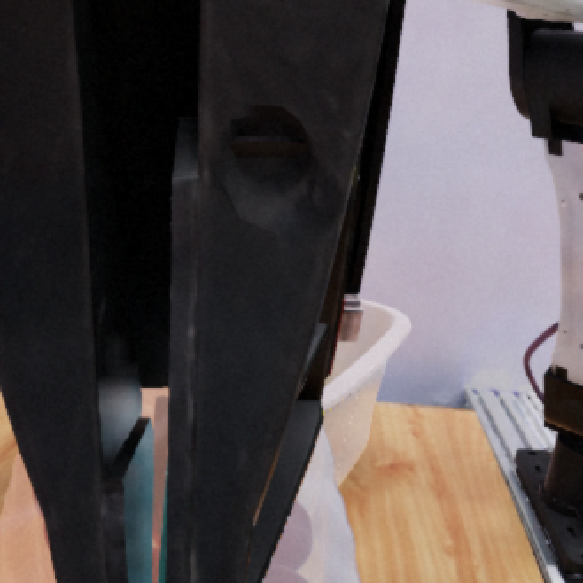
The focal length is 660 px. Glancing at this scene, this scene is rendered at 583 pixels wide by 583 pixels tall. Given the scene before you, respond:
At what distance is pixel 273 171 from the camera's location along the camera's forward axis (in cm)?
7.5

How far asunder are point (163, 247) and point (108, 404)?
0.121 feet

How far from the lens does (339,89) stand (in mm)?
72

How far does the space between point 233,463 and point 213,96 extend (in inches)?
1.61

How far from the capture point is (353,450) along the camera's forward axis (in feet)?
1.870

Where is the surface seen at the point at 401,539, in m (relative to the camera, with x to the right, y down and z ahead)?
(0.095, 0.201, 0.511)

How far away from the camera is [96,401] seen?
0.233 feet

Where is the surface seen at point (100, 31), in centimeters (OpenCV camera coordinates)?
(-2.5, -3.7, 8.4)

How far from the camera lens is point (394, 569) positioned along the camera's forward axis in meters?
0.471

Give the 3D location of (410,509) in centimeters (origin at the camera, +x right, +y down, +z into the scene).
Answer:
(11.0, 19.0, 55.8)

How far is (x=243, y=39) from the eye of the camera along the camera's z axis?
0.228 feet

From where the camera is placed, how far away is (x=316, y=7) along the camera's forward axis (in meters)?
0.069

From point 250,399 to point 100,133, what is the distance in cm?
4.1

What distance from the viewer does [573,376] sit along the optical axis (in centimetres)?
48.2

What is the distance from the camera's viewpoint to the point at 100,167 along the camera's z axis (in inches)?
3.28
